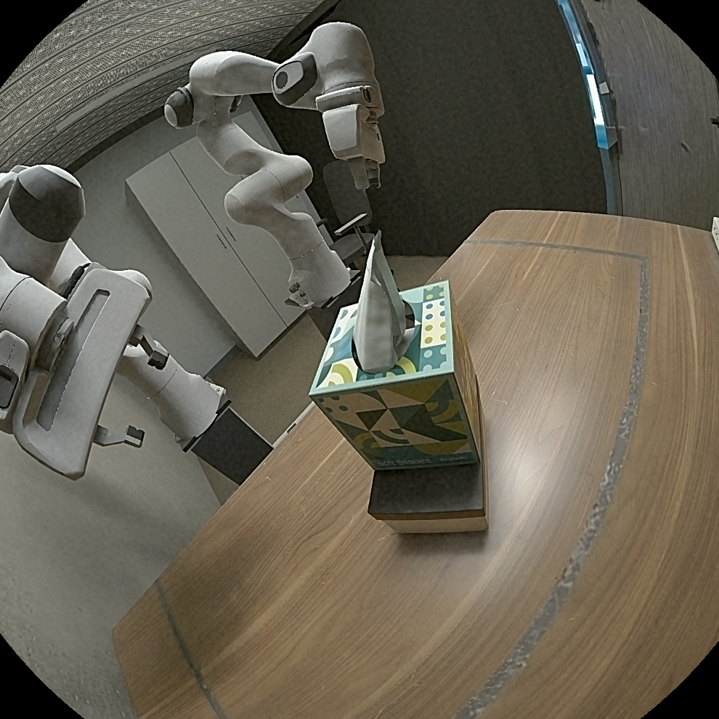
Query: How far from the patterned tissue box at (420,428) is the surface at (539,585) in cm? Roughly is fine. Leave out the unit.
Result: 21
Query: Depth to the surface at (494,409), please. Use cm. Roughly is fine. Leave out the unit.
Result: 39
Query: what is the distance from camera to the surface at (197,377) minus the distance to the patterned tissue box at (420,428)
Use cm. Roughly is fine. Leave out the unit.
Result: 43
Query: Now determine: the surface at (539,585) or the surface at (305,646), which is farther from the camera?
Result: surface at (305,646)
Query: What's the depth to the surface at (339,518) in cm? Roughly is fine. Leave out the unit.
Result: 37
